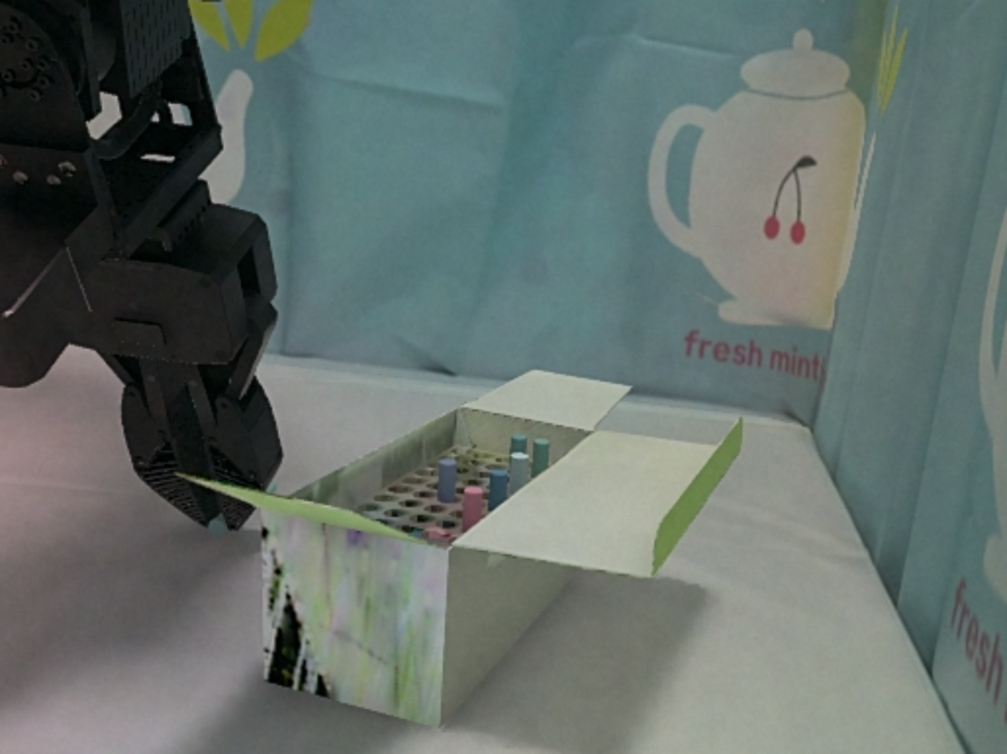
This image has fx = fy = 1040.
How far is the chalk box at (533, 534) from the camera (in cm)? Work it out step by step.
True span: about 18.9 cm
Opposite edges: (262, 613), (720, 481)
Span in pixels = sqrt((720 - 262)^2 + (613 - 481)^2) = 477 px
Depth = focal length * true span / span in pixels = 1040 * 18.9 / 477 = 41.2 cm
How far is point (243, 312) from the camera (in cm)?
44.5
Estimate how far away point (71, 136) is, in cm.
35.2
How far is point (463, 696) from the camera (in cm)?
41.6
